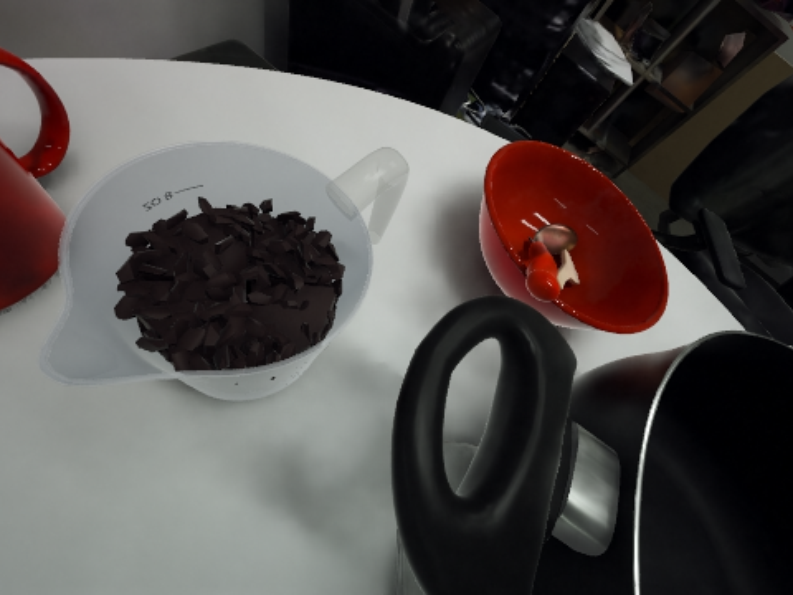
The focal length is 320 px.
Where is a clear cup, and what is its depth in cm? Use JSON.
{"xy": [86, 242], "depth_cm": 8.9}
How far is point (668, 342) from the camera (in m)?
0.299
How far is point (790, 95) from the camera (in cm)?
77.9
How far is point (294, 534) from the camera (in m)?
0.139
